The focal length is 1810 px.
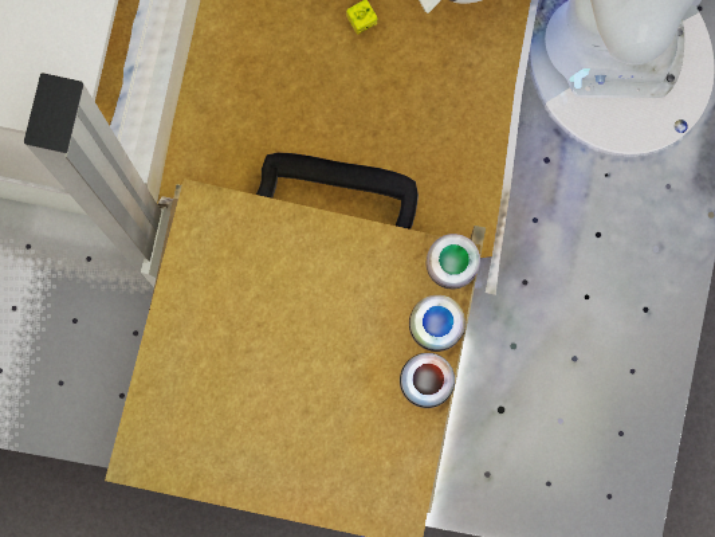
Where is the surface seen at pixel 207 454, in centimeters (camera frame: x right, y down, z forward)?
(-19.5, 24.1, 235.2)

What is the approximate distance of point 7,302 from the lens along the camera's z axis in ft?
9.170

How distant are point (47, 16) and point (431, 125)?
2.567ft

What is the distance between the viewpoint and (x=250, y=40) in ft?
8.710

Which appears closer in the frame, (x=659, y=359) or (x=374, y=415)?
(x=374, y=415)

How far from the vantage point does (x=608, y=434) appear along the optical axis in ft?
9.126

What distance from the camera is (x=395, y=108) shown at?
2.645 metres

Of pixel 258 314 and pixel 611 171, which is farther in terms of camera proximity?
pixel 611 171

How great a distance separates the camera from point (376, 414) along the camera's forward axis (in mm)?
2362

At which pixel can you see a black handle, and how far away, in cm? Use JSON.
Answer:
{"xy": [333, 172], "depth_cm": 246.7}

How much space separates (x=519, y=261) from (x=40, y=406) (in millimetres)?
770

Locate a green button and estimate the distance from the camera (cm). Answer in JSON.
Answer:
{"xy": [442, 242], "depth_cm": 235.2}

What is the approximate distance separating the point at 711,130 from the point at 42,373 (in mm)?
1109

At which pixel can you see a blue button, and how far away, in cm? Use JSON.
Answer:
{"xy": [417, 312], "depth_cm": 233.9}

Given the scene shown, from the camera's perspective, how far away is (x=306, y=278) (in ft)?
7.815

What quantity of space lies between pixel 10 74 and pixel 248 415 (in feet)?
1.948

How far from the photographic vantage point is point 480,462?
9.102 ft

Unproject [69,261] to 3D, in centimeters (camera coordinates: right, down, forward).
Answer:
(-44.6, -1.1, 280.4)

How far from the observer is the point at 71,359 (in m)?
2.786

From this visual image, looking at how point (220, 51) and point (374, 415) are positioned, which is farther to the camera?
point (220, 51)

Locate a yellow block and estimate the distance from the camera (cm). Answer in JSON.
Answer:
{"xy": [364, 15], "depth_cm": 263.7}

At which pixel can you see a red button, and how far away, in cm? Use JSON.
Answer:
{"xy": [416, 399], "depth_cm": 232.7}
